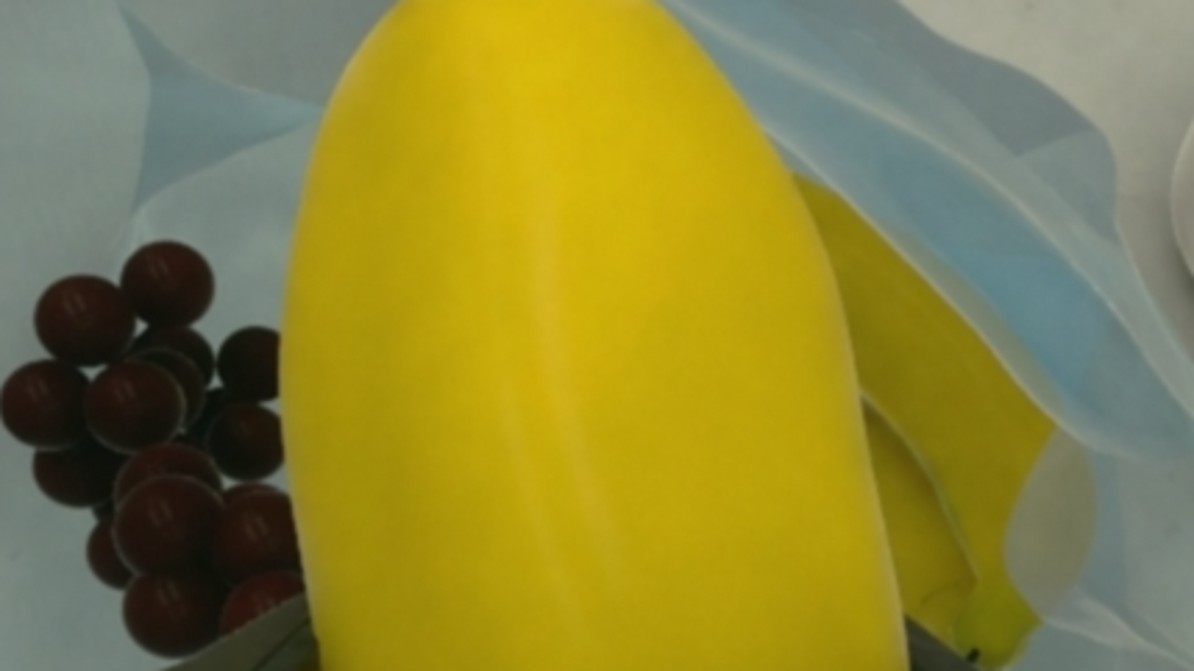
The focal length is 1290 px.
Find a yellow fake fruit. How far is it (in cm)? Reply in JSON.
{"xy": [521, 580], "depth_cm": 9.7}
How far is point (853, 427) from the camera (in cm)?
11.7
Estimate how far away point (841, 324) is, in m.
0.125
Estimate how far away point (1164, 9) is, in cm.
45.5
